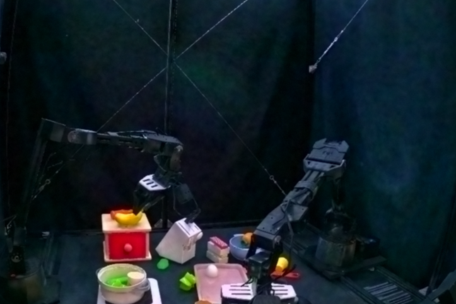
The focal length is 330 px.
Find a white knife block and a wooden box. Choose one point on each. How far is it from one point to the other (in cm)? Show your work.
White knife block: pixel (173, 245), depth ≈ 100.9 cm
Wooden box: pixel (131, 246), depth ≈ 99.9 cm
Difference across the image ≈ 12.9 cm
Depth difference = 100.9 - 99.9 = 1.0 cm
Total distance = √(difference across the image² + depth difference²) = √(12.9² + 1.0²) = 12.9 cm
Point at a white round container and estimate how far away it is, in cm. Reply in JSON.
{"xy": [128, 293], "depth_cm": 70.9}
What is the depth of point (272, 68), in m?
1.271
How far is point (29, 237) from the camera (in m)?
1.119
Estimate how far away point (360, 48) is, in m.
1.025
